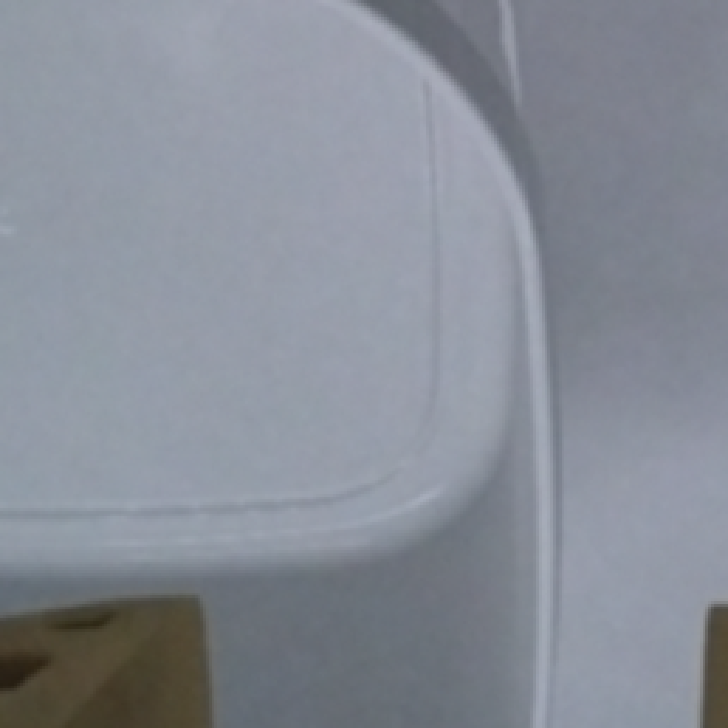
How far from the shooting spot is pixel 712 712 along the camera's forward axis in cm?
10.2

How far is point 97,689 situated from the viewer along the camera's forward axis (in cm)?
7.6

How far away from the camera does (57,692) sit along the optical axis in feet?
0.250

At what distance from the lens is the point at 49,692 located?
7.6cm
